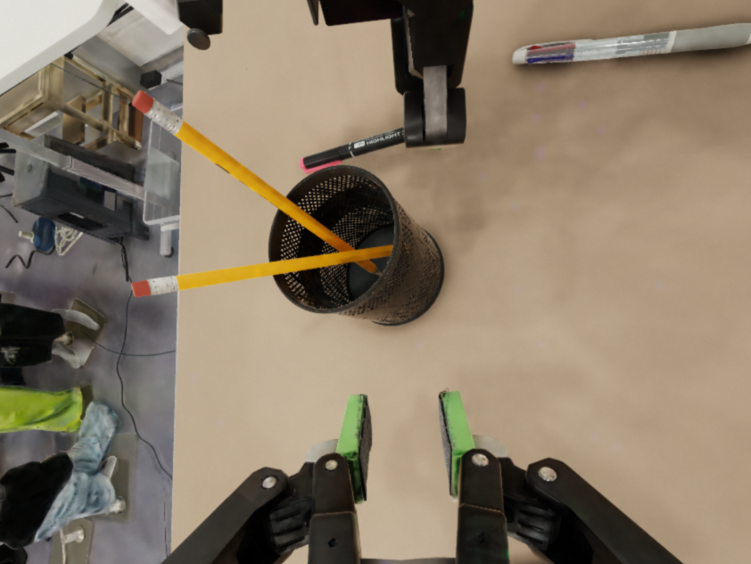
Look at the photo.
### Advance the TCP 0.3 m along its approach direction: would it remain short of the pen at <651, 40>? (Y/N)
N.

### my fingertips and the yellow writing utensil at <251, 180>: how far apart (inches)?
5.4 in.

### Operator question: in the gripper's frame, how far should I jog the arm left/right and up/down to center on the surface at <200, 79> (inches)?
Left: 9.0 in / up: 8.0 in.

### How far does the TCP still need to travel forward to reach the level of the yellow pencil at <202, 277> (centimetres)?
3.4 cm.

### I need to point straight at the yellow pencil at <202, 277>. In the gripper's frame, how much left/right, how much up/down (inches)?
Left: 4.0 in / up: 2.1 in.

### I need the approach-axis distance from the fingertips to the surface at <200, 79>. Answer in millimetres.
325 mm.

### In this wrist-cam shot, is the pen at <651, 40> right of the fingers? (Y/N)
Y.

